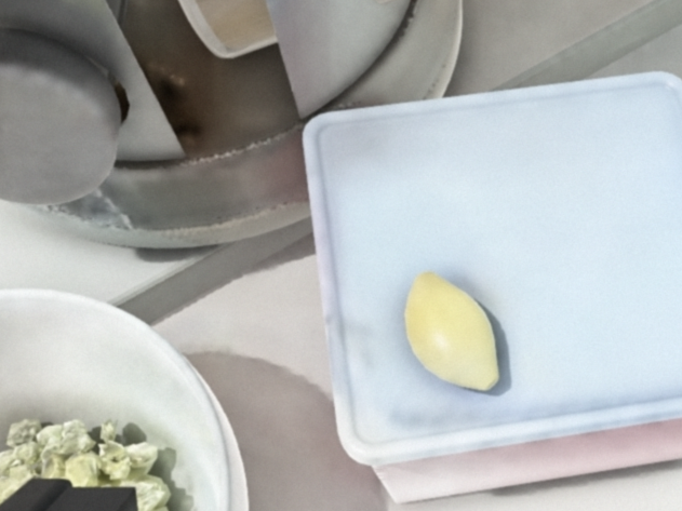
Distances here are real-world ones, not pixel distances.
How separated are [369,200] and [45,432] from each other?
123mm

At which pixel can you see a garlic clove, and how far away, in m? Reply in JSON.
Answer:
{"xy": [459, 359], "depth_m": 0.195}

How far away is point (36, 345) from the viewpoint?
0.260 metres

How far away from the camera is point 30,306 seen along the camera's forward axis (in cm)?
24.4

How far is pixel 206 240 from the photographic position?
0.293 meters

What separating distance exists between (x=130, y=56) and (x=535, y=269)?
0.396ft

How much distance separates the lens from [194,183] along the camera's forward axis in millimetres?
280

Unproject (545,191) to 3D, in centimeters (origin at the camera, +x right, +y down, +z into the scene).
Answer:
(5.5, -1.7, 22.8)

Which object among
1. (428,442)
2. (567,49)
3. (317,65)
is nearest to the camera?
(428,442)

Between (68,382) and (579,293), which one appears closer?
(579,293)

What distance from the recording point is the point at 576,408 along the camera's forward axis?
197 mm

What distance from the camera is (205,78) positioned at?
29.3 cm

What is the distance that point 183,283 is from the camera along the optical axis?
11.97 inches

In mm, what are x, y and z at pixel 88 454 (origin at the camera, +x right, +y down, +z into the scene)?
(-73, 59, 258)

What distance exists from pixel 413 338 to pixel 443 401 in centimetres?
1.7

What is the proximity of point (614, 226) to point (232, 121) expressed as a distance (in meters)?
0.128

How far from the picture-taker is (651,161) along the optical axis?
0.228 m

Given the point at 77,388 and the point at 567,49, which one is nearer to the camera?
the point at 77,388
